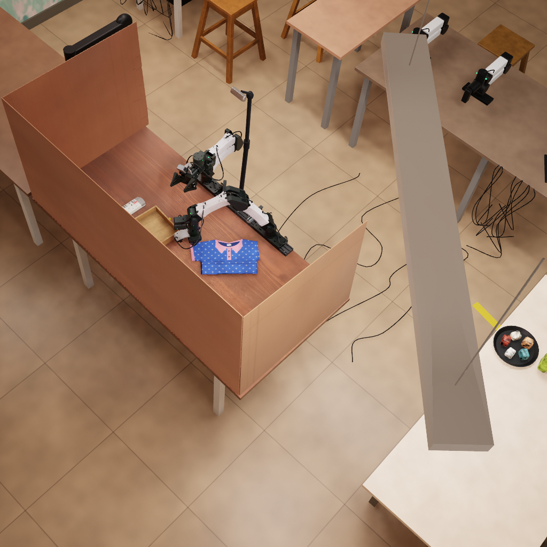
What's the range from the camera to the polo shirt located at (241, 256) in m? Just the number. 3.98
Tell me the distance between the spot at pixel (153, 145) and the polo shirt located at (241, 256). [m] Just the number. 0.92
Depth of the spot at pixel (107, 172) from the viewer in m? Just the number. 4.22
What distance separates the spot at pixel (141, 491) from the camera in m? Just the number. 4.03
